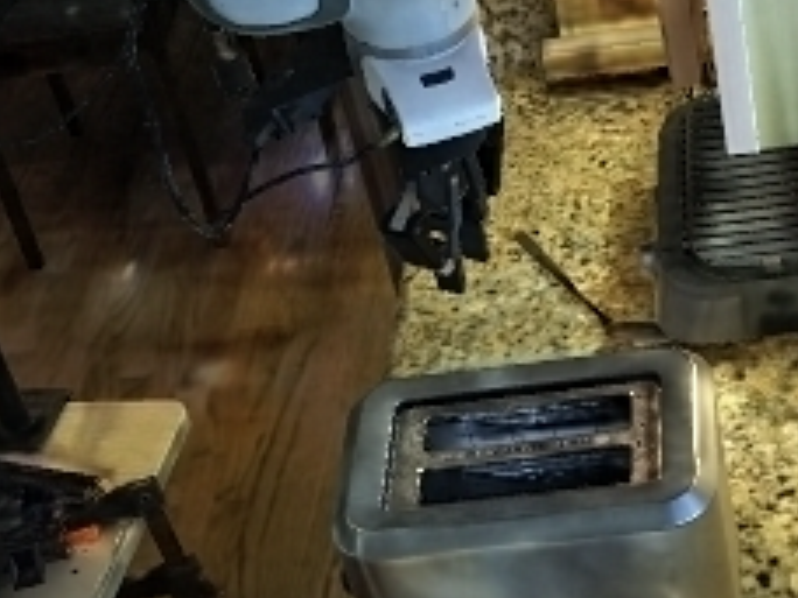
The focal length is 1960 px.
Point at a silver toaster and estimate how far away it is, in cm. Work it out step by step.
Pixel: (544, 526)
Opposite edges: (340, 558), (734, 514)
Span in the image = √((734 − 340)² + (558 − 514)²) = 396 px
Physical span ≈ 26.6 cm
Distance from the camera = focal length × physical span / span in the image = 1960 × 26.6 / 396 = 131.7 cm
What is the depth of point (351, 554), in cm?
130.2
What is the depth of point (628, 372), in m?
1.38
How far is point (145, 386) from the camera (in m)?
3.29
